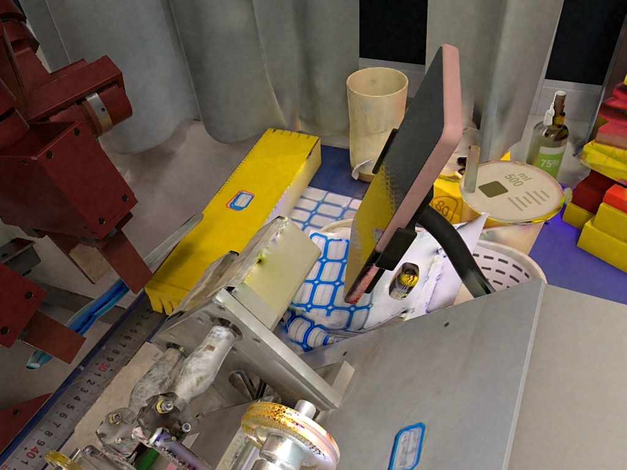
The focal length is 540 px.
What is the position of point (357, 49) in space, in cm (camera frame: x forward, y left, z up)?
(70.1, -5.8, 24.2)

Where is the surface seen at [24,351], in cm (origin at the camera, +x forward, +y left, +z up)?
(153.2, 82.3, -33.2)

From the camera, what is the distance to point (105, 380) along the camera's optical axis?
555mm

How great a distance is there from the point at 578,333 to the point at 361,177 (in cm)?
51.4

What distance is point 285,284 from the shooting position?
36.7 cm

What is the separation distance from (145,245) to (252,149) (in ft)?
1.953

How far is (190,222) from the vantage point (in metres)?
0.551

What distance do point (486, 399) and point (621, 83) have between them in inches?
19.38

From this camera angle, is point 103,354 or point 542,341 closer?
point 542,341

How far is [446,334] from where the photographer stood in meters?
0.329

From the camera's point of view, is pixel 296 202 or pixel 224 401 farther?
pixel 296 202

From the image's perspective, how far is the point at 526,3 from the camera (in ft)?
1.736

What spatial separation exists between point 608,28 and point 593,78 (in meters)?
0.077

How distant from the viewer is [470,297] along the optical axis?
532mm

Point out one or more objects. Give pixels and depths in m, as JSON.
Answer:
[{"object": "yellow block", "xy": [617, 228], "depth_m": 0.600}, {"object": "knife", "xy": [81, 317], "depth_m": 0.457}, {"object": "long steel ruler", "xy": [90, 379], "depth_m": 0.557}, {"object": "phone holder", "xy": [460, 256], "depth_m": 0.340}]

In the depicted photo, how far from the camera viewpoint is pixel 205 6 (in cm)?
68.6

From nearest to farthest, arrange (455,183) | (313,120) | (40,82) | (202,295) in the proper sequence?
(202,295) < (40,82) < (455,183) < (313,120)

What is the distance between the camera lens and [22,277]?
349 millimetres
